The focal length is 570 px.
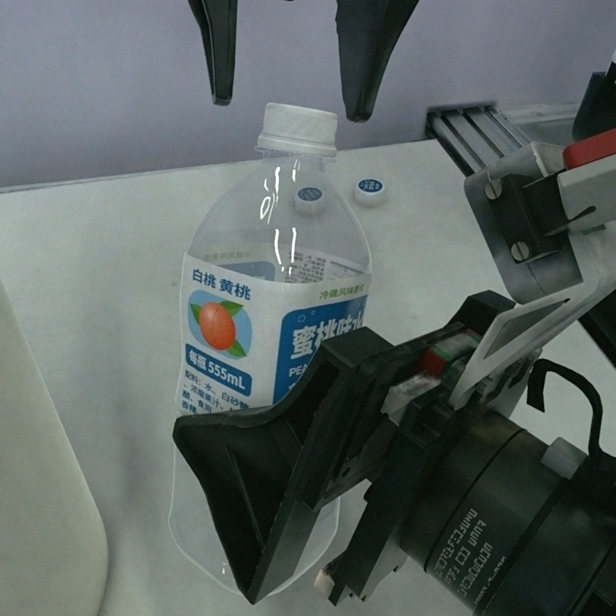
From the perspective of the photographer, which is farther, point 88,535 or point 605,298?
point 605,298

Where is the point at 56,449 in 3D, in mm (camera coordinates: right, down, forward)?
(-109, 61, 245)

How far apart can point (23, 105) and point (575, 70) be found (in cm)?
67.2

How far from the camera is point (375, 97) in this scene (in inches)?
8.52

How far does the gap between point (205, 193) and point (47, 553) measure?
0.426 meters

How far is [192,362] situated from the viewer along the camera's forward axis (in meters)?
0.230

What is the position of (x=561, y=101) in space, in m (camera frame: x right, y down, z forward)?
(0.331, -0.269, 0.740)

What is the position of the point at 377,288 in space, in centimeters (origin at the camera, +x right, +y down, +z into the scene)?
(6.1, -1.7, 49.5)

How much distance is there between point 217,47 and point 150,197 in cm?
42.3

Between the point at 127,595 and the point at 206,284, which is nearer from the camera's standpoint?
the point at 206,284

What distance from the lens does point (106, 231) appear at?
0.554 meters

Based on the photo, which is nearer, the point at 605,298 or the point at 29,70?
the point at 605,298

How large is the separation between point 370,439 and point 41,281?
0.424 meters

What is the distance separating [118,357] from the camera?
1.446ft

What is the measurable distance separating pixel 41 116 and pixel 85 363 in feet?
1.120

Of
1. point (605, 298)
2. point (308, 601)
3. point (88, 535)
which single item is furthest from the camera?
point (605, 298)

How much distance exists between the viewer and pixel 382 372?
0.147m

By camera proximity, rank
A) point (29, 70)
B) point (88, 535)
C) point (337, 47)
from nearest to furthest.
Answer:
point (88, 535), point (29, 70), point (337, 47)

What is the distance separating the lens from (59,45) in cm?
58.3

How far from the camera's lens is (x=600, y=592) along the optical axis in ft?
0.473

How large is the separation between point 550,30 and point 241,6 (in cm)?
37.8

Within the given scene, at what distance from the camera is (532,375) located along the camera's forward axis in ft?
0.610

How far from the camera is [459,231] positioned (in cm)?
55.1
